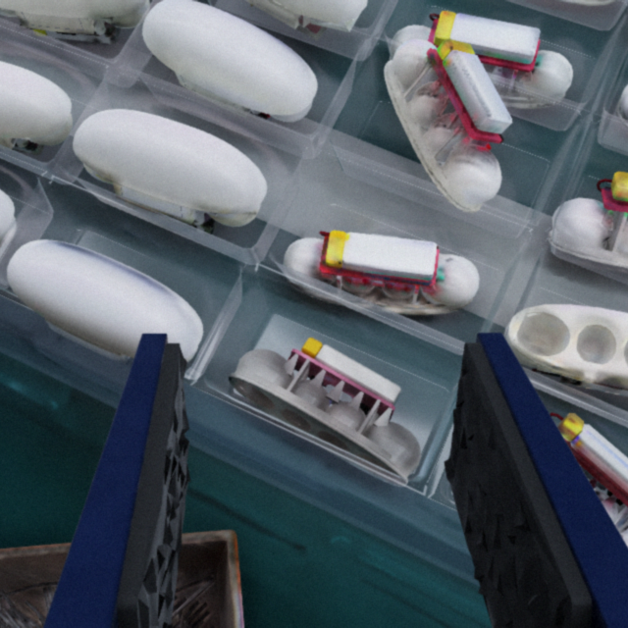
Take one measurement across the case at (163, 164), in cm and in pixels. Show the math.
Real size ≈ 6.0 cm
Edges: (78, 128), (260, 205)
Size in pixels = √((260 - 78)² + (205 - 128)²) = 198 px
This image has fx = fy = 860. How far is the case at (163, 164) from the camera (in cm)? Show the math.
Depth = focal length · real size / size in pixels = 860 · 6.0 / 198 = 26.1 cm
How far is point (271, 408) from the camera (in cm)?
25.4
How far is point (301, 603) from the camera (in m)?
0.251
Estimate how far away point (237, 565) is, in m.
0.226
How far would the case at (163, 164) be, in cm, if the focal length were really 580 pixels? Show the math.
Depth = focal length · real size / size in pixels = 580 · 6.0 / 198 = 17.6 cm
